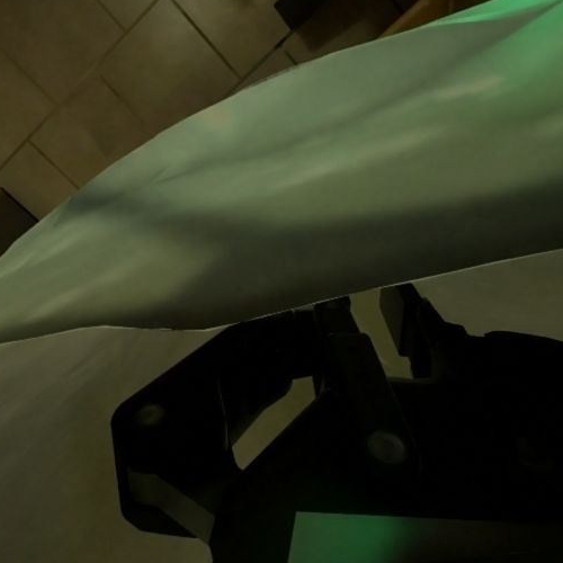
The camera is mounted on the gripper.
Checking: how far is the point at [306, 512] from my camera right now?

6.8cm.

From where this photo was taken, how far away is the point at [125, 474]?

9.3cm.

How far is the point at [200, 350] away from the point at [125, 474]?

2.9cm.

does the point at [200, 350] sit further than 17cm away from the lens

No.

distance from camera to the point at [514, 516]?

6.8cm.

